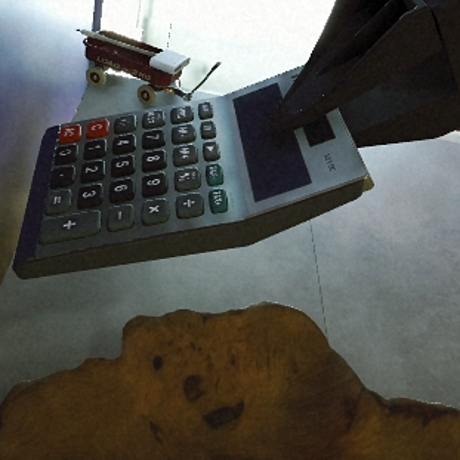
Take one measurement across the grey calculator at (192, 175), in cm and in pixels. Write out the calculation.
Actual size ≈ 14.0 cm
Endpoints: (24, 217), (351, 136)
Apparent size = √((351 - 24)² + (217 - 136)²) = 337 px
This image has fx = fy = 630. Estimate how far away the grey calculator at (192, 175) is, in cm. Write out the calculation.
Depth = focal length × actual size / apparent size = 630 × 14.0 / 337 = 26.2 cm
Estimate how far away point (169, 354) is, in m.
0.342
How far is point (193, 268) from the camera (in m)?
0.465
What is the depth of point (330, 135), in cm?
26.5
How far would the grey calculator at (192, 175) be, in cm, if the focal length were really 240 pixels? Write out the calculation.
Depth = focal length × actual size / apparent size = 240 × 14.0 / 337 = 10.0 cm
